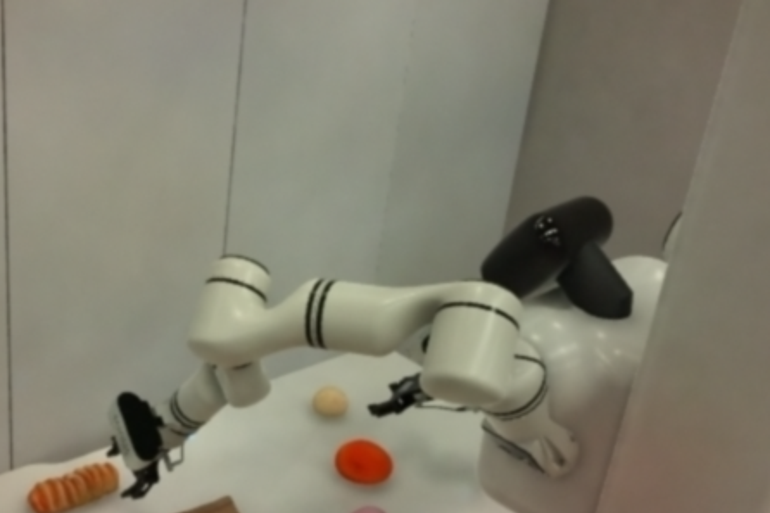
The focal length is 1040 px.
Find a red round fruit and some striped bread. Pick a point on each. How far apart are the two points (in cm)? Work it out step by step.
Red round fruit: pixel (375, 467), depth ≈ 167.3 cm
Striped bread: pixel (45, 505), depth ≈ 152.6 cm
Gap across the image ≈ 49.7 cm
Depth gap = 167.3 - 152.6 = 14.7 cm
Distance = √(gap across the image² + depth gap²) = √(49.7² + 14.7²) = 51.8 cm
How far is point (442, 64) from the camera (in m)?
1.961
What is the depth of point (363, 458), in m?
1.681
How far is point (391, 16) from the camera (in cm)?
181.8
